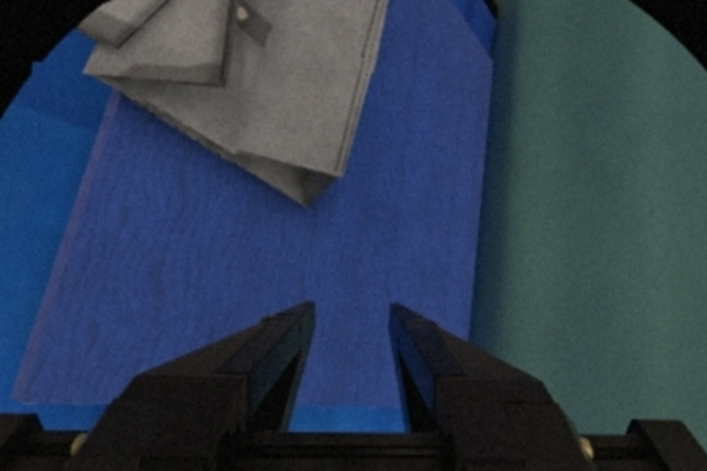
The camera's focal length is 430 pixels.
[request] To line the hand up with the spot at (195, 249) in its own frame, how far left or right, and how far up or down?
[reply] To line the gripper up with the spot at (195, 249) in its own frame, it should move 101 mm to the left and 26 mm down.
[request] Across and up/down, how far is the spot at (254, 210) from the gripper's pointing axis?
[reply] Aligning the claw with the spot at (254, 210) in the end effector's frame takes 74 mm to the left and 18 mm down.
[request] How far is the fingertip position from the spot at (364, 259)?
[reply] The fingertips are 221 mm from the spot at (364, 259).
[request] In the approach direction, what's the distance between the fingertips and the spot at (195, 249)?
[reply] Something like 98 mm.
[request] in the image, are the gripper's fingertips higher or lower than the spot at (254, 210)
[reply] In the image, the gripper's fingertips appear lower than the spot at (254, 210).
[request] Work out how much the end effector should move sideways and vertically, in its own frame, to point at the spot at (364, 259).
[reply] The sideways and vertical offset from the gripper's axis to the spot at (364, 259) is 1 mm to the right and 92 mm down.
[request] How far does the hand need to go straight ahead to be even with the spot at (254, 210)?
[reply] About 141 mm.
